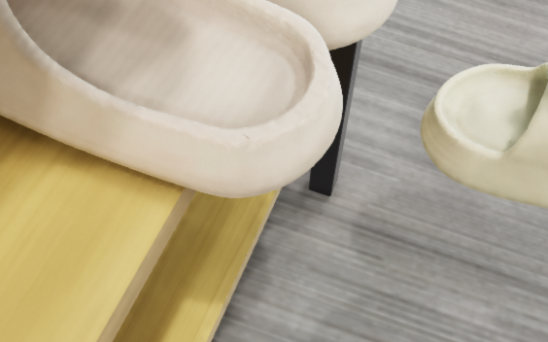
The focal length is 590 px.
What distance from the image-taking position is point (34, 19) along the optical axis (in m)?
0.289

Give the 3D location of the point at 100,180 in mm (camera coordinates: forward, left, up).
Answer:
(265, 74, -4)

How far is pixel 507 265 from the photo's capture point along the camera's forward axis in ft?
1.897

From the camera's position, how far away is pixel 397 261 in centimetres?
58.1

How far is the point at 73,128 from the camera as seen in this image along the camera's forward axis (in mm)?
259

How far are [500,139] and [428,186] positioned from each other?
0.895 ft

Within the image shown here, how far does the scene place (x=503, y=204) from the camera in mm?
618

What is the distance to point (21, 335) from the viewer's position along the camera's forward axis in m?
0.227

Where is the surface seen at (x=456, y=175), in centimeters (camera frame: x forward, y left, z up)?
(35.9, -11.5, -0.3)

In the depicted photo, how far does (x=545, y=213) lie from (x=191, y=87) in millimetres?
486

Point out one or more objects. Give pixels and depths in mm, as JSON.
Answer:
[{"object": "slipper", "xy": [101, 3], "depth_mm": 293}]

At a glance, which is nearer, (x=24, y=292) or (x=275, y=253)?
(x=24, y=292)

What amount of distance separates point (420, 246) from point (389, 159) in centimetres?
10.9

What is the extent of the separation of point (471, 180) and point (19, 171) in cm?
24.8

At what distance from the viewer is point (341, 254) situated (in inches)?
23.05

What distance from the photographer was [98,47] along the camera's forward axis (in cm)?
28.1

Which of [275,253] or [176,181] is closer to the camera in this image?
[176,181]
